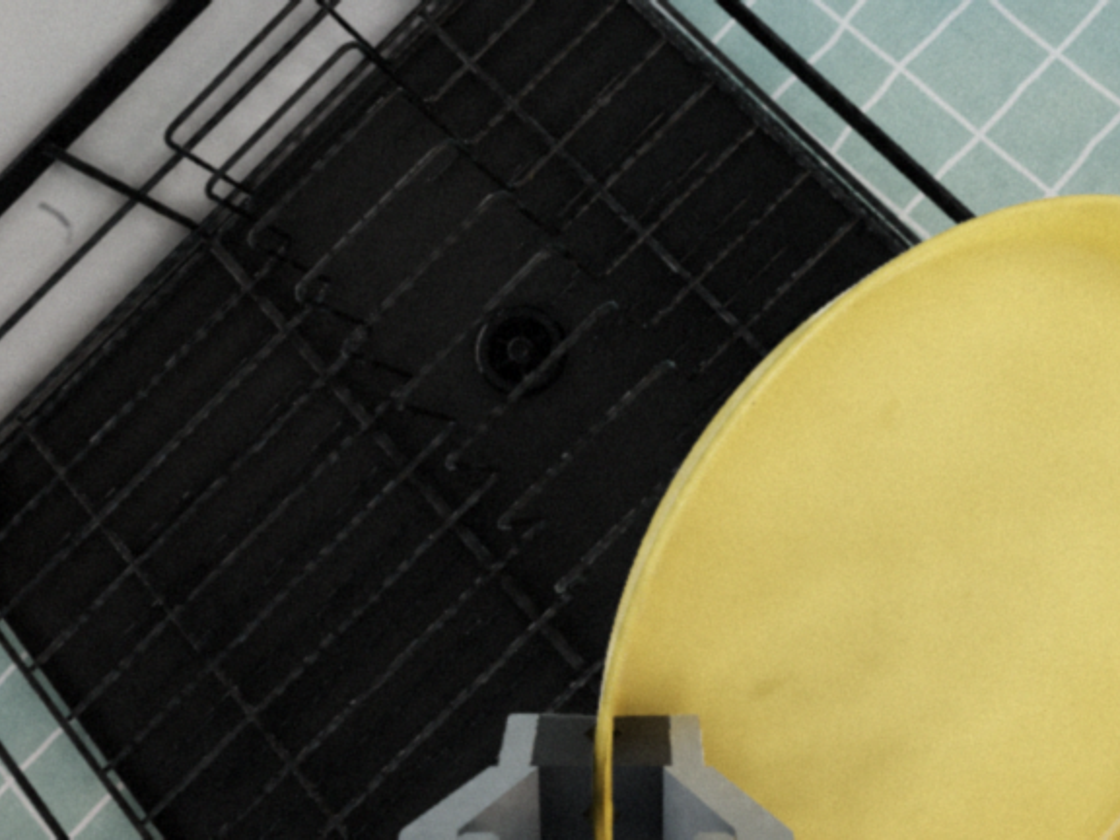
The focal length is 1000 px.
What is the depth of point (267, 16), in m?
0.41
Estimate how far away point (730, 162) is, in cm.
45.1
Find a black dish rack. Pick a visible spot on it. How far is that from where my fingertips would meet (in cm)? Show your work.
Where the fingertips would meet: pixel (605, 745), depth ≈ 17.4 cm
Black dish rack: pixel (463, 399), depth ≈ 46.0 cm
Ahead = object depth − fingertip depth = 46.0 − 17.4 = 28.6 cm
Right of the fingertips ≈ -7.4 cm
Down from the fingertips ≈ -6.6 cm
Straight-line distance = √(ahead² + right² + down²) = √(28.6² + (-7.4)² + (-6.6)²) = 30.3 cm
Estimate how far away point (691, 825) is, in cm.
14.8
